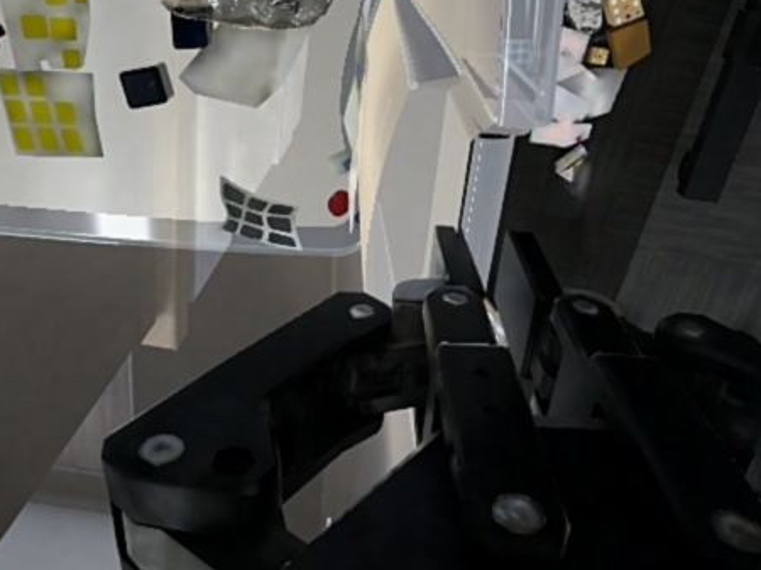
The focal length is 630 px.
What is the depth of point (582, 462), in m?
0.09
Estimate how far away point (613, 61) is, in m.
1.23
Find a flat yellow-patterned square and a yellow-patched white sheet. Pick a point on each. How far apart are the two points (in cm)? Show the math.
Flat yellow-patterned square: at (46, 102), depth ≈ 42.6 cm
Yellow-patched white sheet: at (34, 14), depth ≈ 39.9 cm
Gap across the image ≈ 4.9 cm
Depth gap = 42.6 - 39.9 = 2.7 cm
Straight-line distance = √(gap across the image² + depth gap²) = √(4.9² + 2.7²) = 5.6 cm
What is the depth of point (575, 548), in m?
0.08
